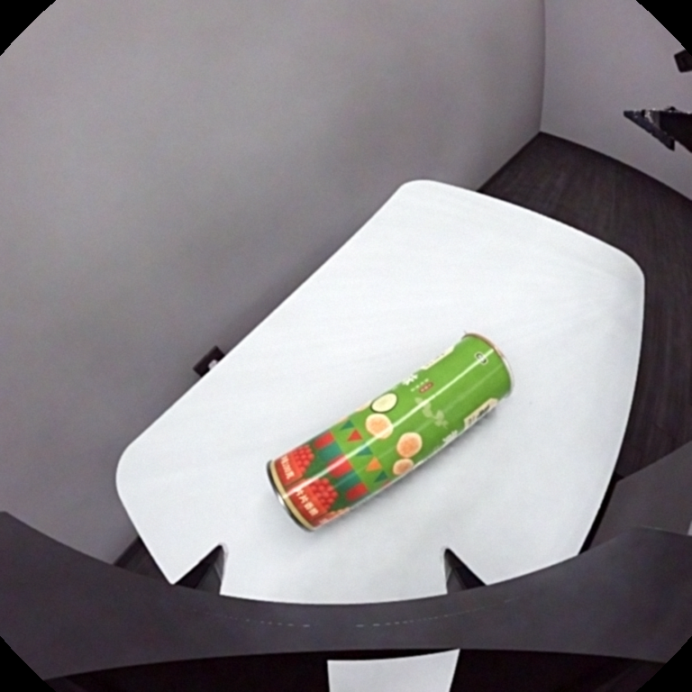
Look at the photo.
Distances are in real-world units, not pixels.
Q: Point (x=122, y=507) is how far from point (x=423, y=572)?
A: 946 mm
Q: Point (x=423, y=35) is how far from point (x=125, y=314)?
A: 1206 mm
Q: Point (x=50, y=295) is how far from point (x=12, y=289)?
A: 79 mm
